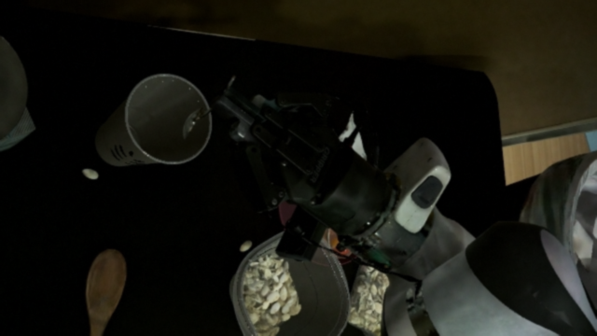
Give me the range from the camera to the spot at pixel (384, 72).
It's roughly 111.0 centimetres from the lens.

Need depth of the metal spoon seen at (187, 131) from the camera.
It's about 64.8 centimetres away.

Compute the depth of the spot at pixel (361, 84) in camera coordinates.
About 107.8 centimetres.

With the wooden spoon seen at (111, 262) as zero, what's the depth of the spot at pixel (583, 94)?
71.5 centimetres behind.

